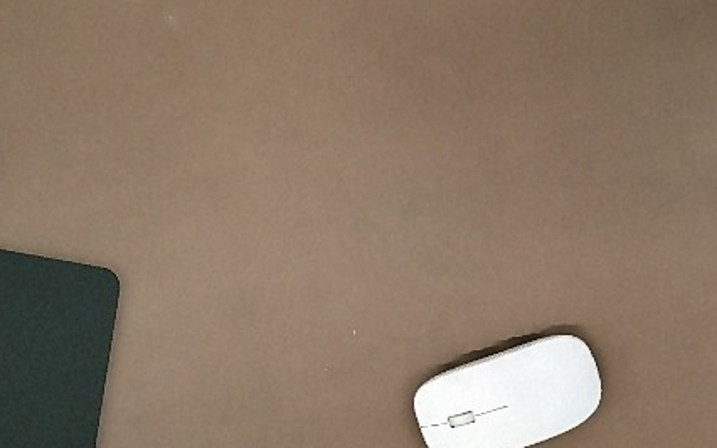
Question: The white mouse at column 480, row 405: less than 21 centimeters from camera?
Answer: no

Question: Camera distance of the spot at column 135, row 322?
Answer: approximately 54.1 centimeters

Question: I want to know how far the spot at column 398, row 273 is from the camera.
Answer: approximately 53.1 centimeters

Question: Estimate depth: the spot at column 487, row 191.
Answer: approximately 52.4 centimeters

Question: depth of the spot at column 140, row 282
Answer: approximately 53.8 centimeters

Question: the depth at the spot at column 111, row 46?
Answer: approximately 52.5 centimeters

Question: Distance of the spot at column 477, row 354 from the lens?
Answer: approximately 53.4 centimeters

Question: Range to the spot at column 88, row 96?
Answer: approximately 52.8 centimeters

